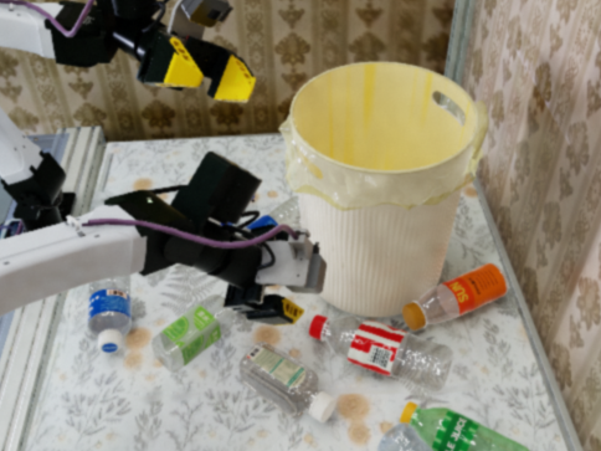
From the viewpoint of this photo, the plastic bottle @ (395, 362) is 91.6 cm away.
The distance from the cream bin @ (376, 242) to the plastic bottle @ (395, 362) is 16.6 cm.
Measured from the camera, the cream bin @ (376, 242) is 90.3 cm away.
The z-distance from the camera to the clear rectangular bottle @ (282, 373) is 89.1 cm.
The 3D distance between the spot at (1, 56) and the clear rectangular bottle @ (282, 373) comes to 85.3 cm.
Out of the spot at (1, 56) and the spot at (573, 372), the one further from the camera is the spot at (1, 56).
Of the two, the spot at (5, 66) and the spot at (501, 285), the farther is the spot at (5, 66).
